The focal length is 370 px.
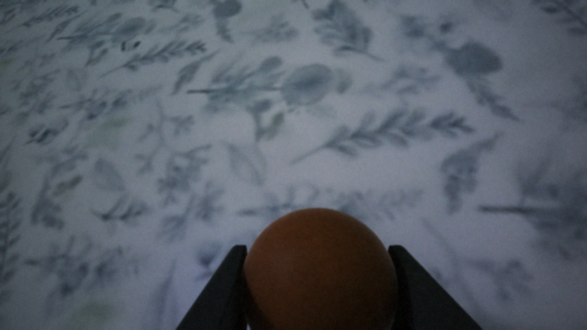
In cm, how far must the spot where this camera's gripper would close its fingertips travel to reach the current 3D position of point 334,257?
2.6

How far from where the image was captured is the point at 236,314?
0.247ft

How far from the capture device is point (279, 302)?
0.227ft

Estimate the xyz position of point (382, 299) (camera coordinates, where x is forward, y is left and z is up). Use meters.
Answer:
(0.072, -0.017, -0.026)

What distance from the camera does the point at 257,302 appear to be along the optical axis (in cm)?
7.3

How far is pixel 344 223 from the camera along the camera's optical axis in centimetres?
7.8

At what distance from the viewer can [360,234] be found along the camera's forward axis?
77mm

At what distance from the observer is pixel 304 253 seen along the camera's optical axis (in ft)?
0.232

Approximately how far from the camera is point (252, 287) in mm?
74

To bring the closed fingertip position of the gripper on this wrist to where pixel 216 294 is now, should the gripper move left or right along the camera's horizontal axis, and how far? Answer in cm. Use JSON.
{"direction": "left", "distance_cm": 2.0}

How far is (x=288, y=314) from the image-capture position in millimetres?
68

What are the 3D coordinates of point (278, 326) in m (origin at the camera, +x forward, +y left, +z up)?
(0.070, 0.003, -0.031)

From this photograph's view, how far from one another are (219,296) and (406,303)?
38 mm

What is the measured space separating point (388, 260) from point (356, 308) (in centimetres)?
1.4

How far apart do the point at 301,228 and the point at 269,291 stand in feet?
0.045

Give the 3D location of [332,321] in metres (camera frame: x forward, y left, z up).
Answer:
(0.067, -0.007, -0.029)

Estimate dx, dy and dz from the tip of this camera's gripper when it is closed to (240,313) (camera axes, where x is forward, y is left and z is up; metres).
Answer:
(-0.012, 0.018, -0.009)

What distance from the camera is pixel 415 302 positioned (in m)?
0.071

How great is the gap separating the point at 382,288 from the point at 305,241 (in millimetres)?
18

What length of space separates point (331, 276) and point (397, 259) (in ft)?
0.072
